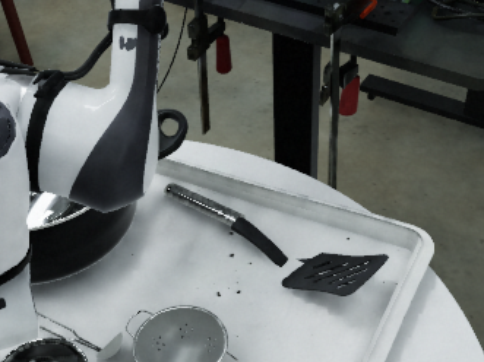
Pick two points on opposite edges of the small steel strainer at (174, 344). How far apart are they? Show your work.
Actual size ≈ 9.7 cm
Endpoints: (133, 348), (227, 340)
Size in pixels = sqrt((227 - 133)^2 + (348 - 340)^2) = 94 px
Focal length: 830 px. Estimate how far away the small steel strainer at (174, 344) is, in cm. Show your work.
Depth = focal length * actual size / size in pixels = 830 * 9.7 / 94 = 85.6 cm
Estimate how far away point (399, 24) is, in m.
1.04
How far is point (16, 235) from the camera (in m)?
0.66
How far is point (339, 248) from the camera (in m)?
0.99
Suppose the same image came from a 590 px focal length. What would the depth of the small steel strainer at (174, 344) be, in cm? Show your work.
Depth = focal length * actual size / size in pixels = 590 * 9.7 / 94 = 60.9 cm
